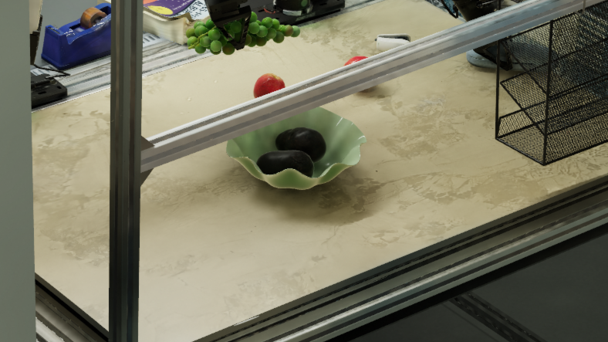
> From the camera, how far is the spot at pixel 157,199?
3.59 meters
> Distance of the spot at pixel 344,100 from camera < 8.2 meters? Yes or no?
yes
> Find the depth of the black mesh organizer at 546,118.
3.52 meters
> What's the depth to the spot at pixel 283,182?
3.59 meters
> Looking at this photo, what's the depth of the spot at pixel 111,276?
3.07 meters
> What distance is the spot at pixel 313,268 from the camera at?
3.43 meters
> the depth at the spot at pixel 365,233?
3.52 meters
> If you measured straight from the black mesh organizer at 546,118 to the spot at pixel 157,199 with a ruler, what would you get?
0.62 meters
